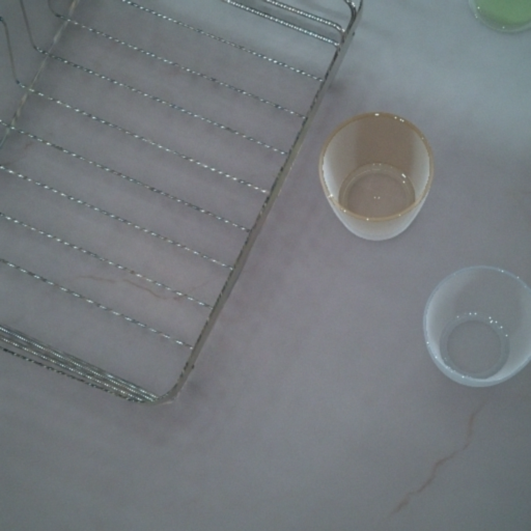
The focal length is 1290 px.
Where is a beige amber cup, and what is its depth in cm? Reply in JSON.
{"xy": [359, 164], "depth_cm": 90.4}
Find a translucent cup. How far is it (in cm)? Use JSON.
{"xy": [477, 322], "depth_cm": 87.6}
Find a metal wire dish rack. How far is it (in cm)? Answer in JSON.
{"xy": [334, 66], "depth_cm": 81.7}
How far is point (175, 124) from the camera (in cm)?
93.6
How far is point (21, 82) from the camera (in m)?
0.955
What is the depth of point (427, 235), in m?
0.899
